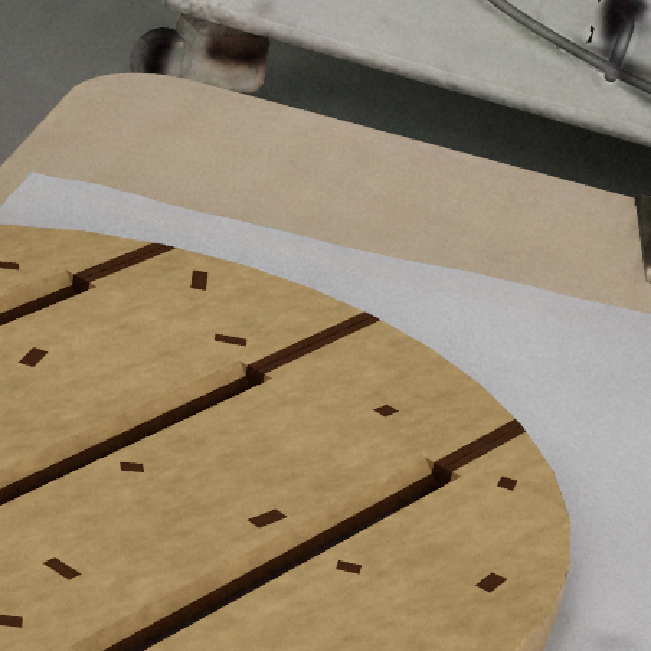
Q1. Which one's nearer, the spot at pixel x=3, y=137 or the light tan slab at x=445, y=585? Reply in plain English.
A1. That would be the light tan slab at x=445, y=585.

Q2. Could you estimate how far the spot at pixel x=81, y=170 is from the camera (centimetres)? A rough figure will do. Reply in plain English.
A2. Roughly 70 centimetres.

Q3. Less than 70 centimetres from the camera: is that where the spot at pixel x=245, y=465 is? Answer yes or no.
A3. yes

